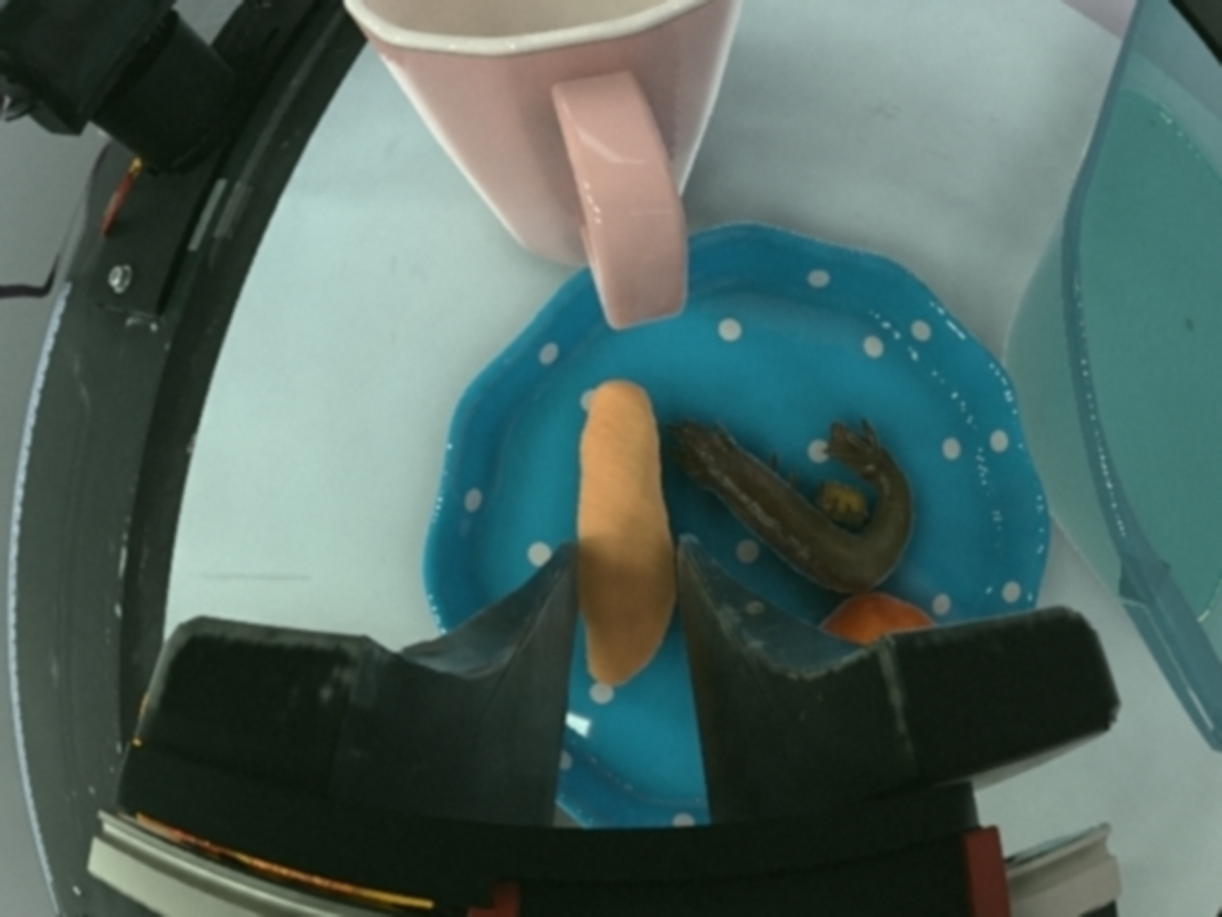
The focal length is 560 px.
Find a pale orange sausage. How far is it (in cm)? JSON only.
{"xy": [629, 549], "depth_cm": 13.9}
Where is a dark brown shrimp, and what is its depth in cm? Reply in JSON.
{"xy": [856, 568], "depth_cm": 14.9}
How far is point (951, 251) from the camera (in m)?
0.178
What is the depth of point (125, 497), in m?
0.184
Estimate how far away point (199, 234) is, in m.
0.192
